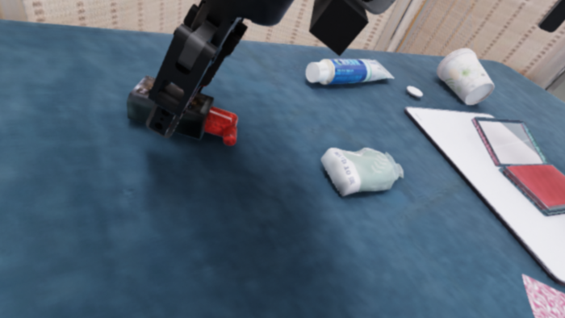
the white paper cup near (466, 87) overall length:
102 mm
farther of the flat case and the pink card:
The flat case
